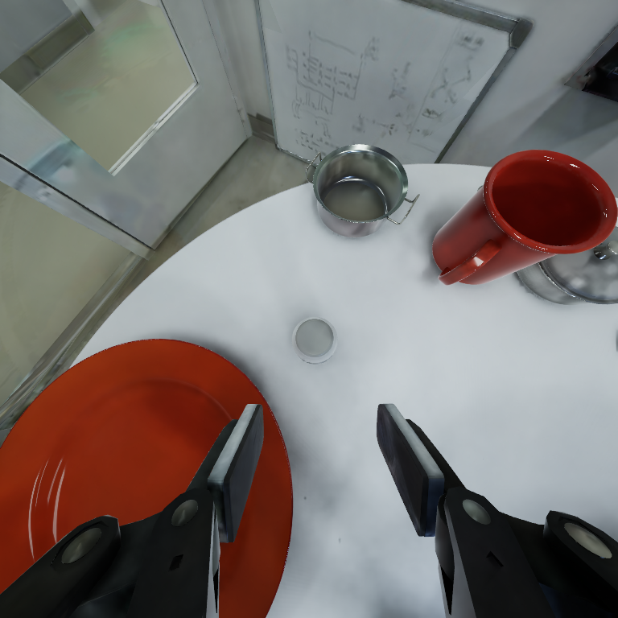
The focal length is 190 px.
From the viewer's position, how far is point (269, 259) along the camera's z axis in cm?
22.5

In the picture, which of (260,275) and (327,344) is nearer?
(327,344)

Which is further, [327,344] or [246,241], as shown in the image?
[246,241]

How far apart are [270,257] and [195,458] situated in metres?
0.215

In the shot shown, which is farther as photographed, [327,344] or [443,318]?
[443,318]

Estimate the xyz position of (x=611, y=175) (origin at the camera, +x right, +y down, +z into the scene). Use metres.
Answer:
(1.005, -0.446, 0.619)

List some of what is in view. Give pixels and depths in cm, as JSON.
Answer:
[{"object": "salt shaker", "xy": [312, 348], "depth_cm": 13.1}, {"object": "silver metal container", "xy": [367, 173], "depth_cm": 23.4}, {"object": "red mug", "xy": [540, 224], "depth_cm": 17.6}]

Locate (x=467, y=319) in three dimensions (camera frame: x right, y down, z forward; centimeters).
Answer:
(17.1, 1.1, 20.2)

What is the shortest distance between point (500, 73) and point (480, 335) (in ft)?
3.013

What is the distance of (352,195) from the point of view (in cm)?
23.9

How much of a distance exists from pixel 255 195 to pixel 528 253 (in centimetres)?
127.5

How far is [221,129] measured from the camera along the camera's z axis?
1051mm

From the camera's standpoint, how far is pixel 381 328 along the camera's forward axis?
0.666ft

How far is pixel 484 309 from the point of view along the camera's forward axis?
0.667 feet

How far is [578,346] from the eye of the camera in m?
0.192

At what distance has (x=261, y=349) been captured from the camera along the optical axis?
0.203 meters

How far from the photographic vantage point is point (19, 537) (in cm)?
15.1

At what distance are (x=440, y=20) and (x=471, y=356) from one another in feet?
3.164
